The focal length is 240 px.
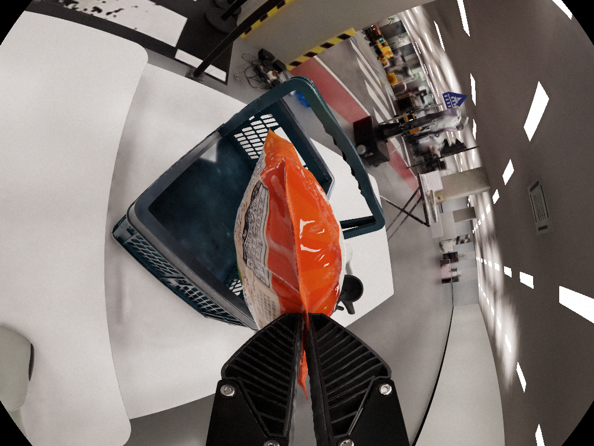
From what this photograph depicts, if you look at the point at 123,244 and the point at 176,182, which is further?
the point at 176,182

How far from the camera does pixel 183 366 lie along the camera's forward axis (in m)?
0.29

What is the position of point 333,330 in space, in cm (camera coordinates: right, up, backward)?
(1.6, -4.7, -9.6)

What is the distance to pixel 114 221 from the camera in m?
0.26

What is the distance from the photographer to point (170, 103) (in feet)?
1.16

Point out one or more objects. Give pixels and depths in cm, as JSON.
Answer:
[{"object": "grey blue plastic crate", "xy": [203, 191], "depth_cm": 38.4}]

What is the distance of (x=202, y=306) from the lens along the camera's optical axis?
1.018 feet

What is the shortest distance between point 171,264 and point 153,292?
0.14 m

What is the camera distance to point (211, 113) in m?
0.43

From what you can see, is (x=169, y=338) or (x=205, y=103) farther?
(x=205, y=103)

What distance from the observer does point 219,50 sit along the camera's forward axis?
103.9cm

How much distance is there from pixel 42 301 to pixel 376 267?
1010 mm

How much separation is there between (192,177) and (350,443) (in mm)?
402

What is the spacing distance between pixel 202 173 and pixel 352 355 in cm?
38.3

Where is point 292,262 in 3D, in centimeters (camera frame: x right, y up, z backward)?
(-0.2, -1.6, -9.4)

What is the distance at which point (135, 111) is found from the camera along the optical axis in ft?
0.98

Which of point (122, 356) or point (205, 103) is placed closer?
point (122, 356)

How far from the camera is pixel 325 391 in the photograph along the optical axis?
0.216ft
